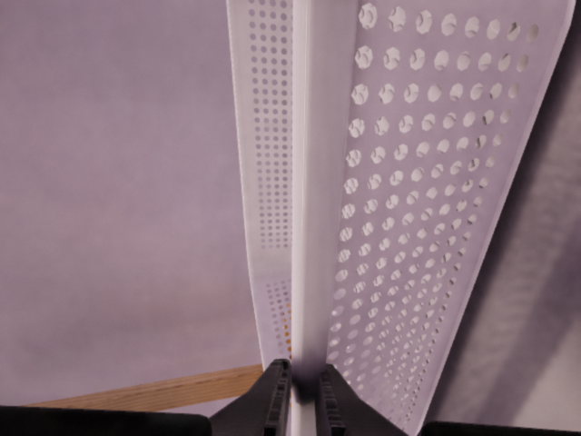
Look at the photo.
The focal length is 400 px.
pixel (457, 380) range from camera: 20.5 cm
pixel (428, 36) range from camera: 9.4 cm
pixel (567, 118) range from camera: 12.3 cm
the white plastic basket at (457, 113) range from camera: 11.2 cm
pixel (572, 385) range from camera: 13.3 cm
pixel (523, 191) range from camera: 14.5 cm
